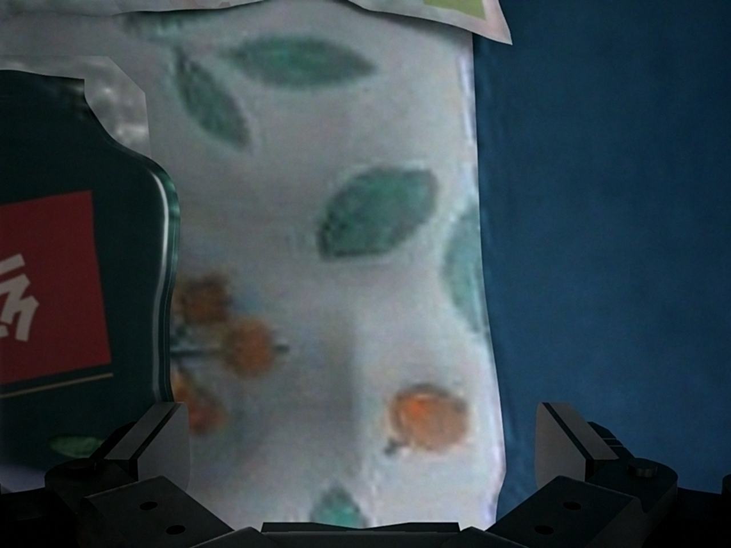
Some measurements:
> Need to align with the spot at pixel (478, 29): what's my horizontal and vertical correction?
34 millimetres to the right, then 108 millimetres up
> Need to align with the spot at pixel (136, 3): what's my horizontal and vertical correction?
71 millimetres to the left, then 118 millimetres up
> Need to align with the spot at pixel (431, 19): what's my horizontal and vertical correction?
21 millimetres to the right, then 112 millimetres up
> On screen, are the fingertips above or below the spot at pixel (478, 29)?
below
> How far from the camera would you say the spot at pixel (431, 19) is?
210 millimetres
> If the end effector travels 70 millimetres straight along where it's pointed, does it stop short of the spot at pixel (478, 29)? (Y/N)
N
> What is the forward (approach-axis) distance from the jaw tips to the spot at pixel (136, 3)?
58 millimetres
